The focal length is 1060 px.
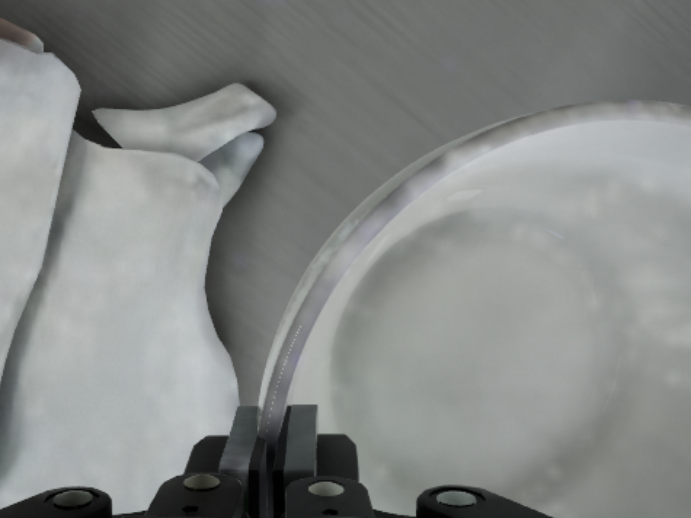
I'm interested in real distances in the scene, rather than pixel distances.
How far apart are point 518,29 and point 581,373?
0.473ft

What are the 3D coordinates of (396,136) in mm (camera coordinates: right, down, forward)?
(17, -42, 359)

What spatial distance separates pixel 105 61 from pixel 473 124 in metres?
0.125

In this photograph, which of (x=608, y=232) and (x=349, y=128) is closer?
(x=608, y=232)

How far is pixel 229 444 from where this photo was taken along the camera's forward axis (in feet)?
0.574

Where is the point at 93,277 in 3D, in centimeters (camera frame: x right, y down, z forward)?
(-7.5, 0.5, 31.4)

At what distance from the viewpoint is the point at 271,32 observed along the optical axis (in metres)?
0.344

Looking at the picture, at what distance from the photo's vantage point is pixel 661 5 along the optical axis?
0.375 meters

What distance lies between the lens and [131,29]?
0.333m

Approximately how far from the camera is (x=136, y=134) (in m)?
0.328

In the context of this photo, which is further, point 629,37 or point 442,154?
point 629,37

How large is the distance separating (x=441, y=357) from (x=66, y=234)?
4.91 inches

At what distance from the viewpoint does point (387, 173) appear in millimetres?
360

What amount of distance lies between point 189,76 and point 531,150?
16.2 cm

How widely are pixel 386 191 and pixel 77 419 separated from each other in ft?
0.570

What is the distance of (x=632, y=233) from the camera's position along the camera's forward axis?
24.5 cm

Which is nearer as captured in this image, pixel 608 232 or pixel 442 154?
pixel 442 154

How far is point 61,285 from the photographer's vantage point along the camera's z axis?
315 mm

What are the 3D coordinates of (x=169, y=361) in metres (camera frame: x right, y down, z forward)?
(-0.053, 0.031, 0.322)

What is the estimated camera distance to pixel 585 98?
0.373m

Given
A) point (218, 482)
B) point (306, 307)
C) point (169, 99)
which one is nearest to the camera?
point (218, 482)

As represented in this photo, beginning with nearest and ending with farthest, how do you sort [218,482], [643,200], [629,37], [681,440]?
[218,482], [643,200], [681,440], [629,37]

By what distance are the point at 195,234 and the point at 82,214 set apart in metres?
0.035
